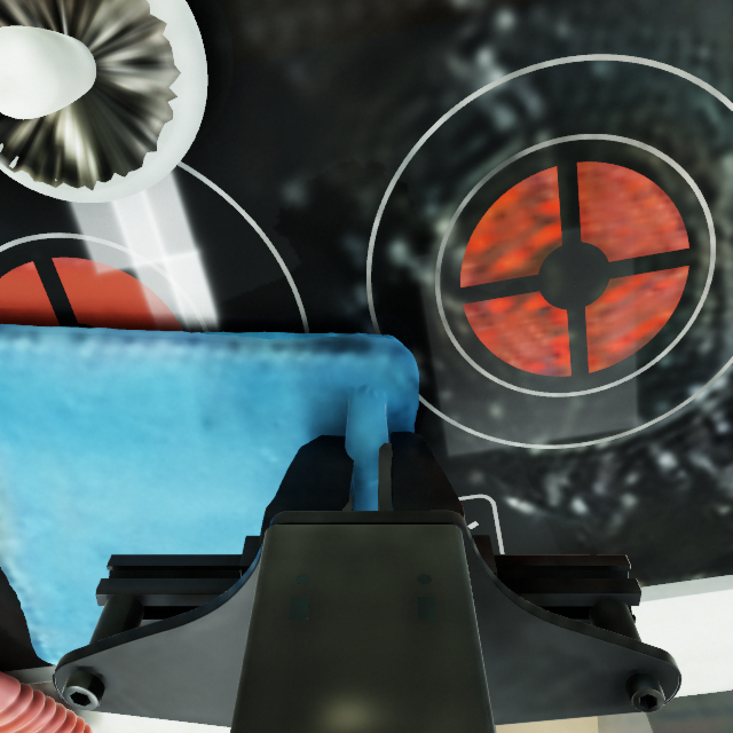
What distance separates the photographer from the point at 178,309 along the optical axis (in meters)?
0.17

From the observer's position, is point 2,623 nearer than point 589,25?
No

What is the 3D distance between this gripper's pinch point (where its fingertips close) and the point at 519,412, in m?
0.04

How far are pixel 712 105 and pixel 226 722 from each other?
14.7 cm

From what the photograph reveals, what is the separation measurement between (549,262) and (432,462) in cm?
5.1

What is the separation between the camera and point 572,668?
0.404 ft

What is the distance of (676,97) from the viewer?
0.15 m

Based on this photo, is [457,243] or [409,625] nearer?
[409,625]

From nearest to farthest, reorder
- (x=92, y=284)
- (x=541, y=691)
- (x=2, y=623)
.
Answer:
(x=541, y=691) → (x=92, y=284) → (x=2, y=623)

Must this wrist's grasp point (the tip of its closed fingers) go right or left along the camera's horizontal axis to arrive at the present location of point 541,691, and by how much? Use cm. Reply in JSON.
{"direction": "right", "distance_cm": 2.9}

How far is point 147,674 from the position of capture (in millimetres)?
124

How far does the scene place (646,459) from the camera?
0.19 m

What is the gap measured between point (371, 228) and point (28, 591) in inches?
5.28

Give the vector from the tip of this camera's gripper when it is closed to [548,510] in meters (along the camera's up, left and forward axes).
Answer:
(-0.014, -0.047, 0.016)

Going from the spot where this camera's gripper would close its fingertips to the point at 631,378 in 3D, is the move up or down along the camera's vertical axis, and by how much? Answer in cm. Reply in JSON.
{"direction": "up", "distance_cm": 2.1}

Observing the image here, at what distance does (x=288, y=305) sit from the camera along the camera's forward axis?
0.17 metres

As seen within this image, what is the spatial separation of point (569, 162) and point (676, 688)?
0.10 metres

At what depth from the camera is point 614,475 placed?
0.19 meters

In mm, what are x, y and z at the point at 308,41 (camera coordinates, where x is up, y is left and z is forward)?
(62, 11, 146)

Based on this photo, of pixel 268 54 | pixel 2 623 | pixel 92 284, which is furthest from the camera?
pixel 2 623

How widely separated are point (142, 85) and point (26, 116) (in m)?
0.02

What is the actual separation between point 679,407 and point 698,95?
7.3cm

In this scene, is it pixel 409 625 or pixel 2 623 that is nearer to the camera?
pixel 409 625

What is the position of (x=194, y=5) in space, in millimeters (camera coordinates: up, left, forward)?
(68, 32, 143)

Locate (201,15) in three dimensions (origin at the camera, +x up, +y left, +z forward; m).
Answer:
(0.066, 0.031, 0.144)

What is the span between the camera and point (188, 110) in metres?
0.13

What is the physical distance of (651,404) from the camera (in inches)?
7.25
